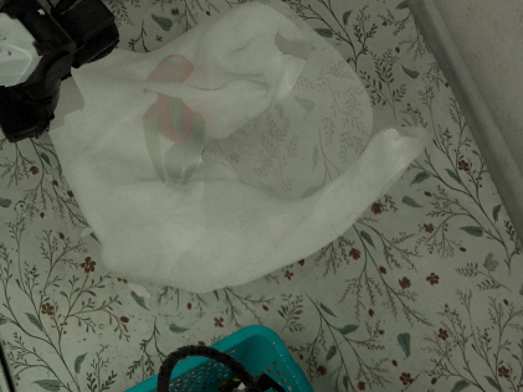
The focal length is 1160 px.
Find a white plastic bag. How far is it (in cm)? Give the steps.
Position in the image: (142, 216)
Opposite edges: (80, 210), (362, 84)
Size in the image = sqrt((362 - 80)^2 + (210 - 84)^2) = 309 px
Physical size: about 36.3 cm
Distance = focal length * physical size / size in the image = 1160 * 36.3 / 309 = 136.3 cm
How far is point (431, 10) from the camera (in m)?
1.69
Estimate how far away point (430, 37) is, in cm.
168.2
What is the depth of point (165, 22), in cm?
160.9
